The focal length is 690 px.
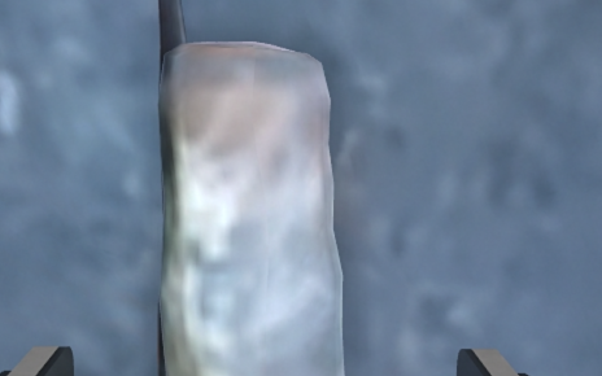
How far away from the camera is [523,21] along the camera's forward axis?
0.562ft

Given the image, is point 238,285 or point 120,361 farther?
point 120,361

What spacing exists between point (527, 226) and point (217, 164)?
0.083 m

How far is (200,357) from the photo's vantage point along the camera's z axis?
167mm

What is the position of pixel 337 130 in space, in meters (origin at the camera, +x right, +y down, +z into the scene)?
(0.009, -0.015, 0.177)

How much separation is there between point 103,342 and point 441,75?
11.4cm

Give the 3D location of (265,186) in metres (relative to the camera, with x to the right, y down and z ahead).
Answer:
(-0.008, 0.000, 0.162)

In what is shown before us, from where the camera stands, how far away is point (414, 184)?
0.180 metres

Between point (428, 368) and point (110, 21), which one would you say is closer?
point (110, 21)

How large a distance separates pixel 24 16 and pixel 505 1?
119 mm

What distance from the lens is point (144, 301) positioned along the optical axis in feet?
0.605

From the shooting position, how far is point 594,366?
19.3 centimetres

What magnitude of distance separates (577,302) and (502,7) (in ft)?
0.268

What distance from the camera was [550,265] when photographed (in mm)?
186

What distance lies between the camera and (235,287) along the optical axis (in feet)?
0.535

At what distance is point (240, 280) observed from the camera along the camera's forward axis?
163mm

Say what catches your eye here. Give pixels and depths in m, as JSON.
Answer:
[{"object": "elongated whitish-brown block", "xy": [240, 336], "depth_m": 0.164}]
